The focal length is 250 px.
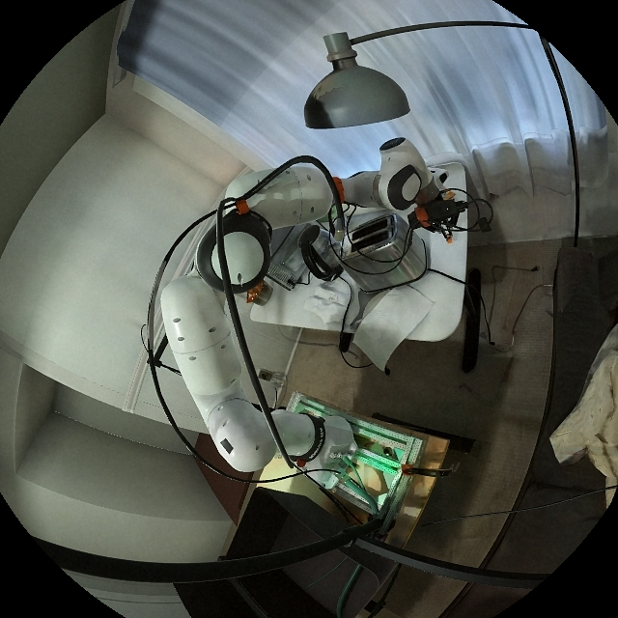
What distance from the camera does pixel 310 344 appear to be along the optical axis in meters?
2.12

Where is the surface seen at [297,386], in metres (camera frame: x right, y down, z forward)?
(-0.093, 0.648, 1.993)

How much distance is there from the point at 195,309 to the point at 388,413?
1.34 meters

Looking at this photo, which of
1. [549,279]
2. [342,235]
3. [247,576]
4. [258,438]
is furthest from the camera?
[549,279]

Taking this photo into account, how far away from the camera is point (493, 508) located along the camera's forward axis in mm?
652

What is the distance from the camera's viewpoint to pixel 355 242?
744 millimetres

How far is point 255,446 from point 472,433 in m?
1.15

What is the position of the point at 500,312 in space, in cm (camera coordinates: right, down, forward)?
(106.1, 1.9, 108.5)

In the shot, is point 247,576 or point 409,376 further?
point 409,376

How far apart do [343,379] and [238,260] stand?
1.55 meters

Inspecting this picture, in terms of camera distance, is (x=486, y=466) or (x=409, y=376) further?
(x=409, y=376)

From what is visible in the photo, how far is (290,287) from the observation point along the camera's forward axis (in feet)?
3.97

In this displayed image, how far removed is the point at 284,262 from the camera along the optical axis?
44.54 inches

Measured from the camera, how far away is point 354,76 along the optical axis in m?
0.25

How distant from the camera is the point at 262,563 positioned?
0.711 ft

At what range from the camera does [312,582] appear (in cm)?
42.4

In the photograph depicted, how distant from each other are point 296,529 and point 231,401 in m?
0.56
